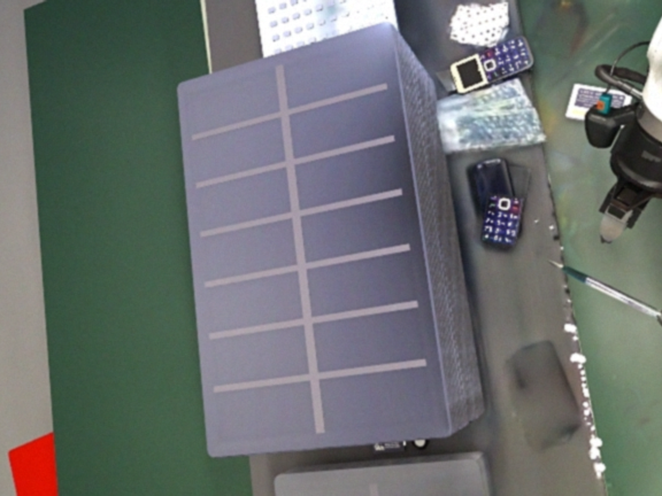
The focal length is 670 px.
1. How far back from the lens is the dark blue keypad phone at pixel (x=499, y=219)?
968 mm
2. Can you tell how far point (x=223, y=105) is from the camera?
939 mm
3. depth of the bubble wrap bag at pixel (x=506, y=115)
976 mm
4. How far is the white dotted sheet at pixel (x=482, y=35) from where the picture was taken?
1024 mm
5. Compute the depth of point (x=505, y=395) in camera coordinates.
952 mm
